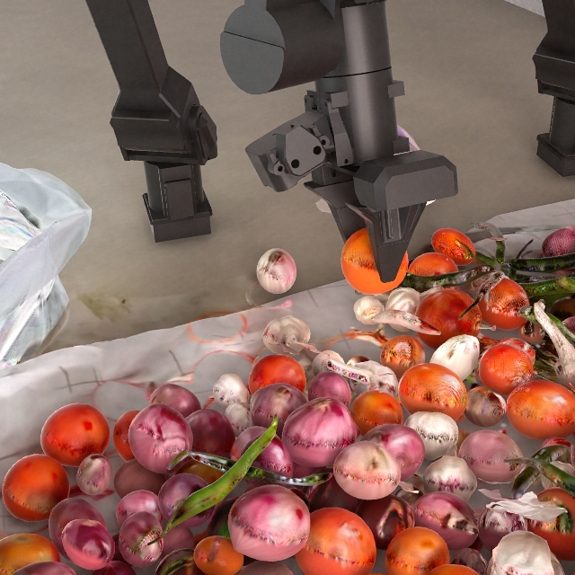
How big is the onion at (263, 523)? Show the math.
True span ≈ 4.9 cm
Endpoints: (228, 523), (309, 523)
Span in pixels = 309 - 228 = 81 px
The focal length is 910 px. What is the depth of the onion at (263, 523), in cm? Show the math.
Depth = focal length * true span / span in pixels = 910 * 4.9 / 81 = 55.0 cm
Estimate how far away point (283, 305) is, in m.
0.830
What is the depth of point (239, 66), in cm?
59.6
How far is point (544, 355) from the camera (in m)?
0.749
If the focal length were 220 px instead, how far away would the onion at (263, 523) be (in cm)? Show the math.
Depth = focal length * true span / span in pixels = 220 * 4.9 / 81 = 13.3 cm
